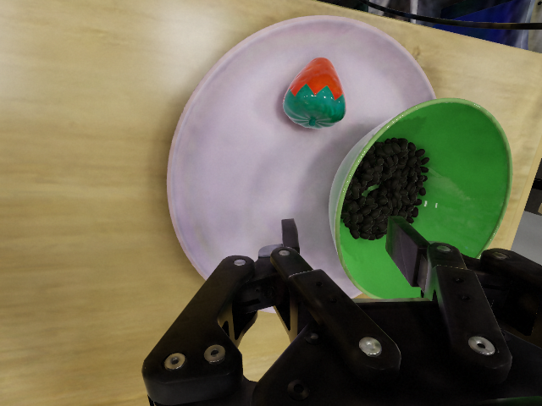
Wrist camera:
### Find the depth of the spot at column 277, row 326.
About 11.8 inches.

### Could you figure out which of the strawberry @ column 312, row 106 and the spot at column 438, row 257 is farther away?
The strawberry @ column 312, row 106.

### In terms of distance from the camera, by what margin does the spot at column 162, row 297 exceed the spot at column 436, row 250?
About 5.2 inches.

